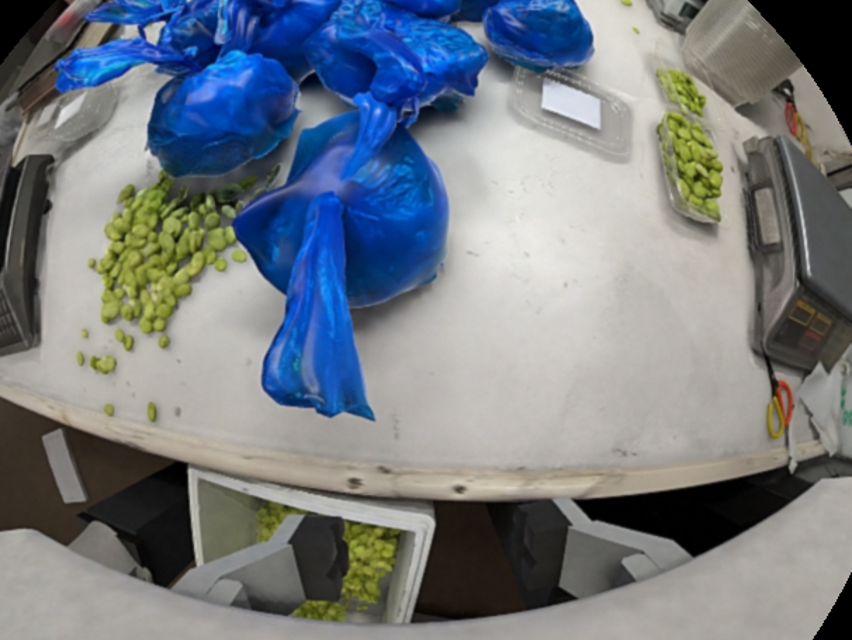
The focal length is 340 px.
Q1. How far is the point at <530, 170> from the tool's pointing line, up or down, in the wrist camera image? Round it. Write numbers in words.
A1. up twenty-four centimetres

Q2. What's the fingertip-to-target distance if the target is the blue bag @ <324, 231>? Round it. Write numbers in words.
A2. eighteen centimetres

Q3. Euclidean distance, fingertips → the point at <405, 75>? Round it. Write numbers in words.
A3. twenty-six centimetres

Q4. sideways + vertical offset from gripper axis to the point at <402, 390>
Round it. Write numbers in words.
A4. left two centimetres, up zero centimetres

Q5. Sideways, where's the point at <530, 170> compared to the fingertips? Round it. Write numbers in words.
A5. right twelve centimetres

Q6. Suppose you drive the end effector forward by 50 centimetres. Would you still come up short of the point at <402, 390>? Reply YES or NO.
A6. NO

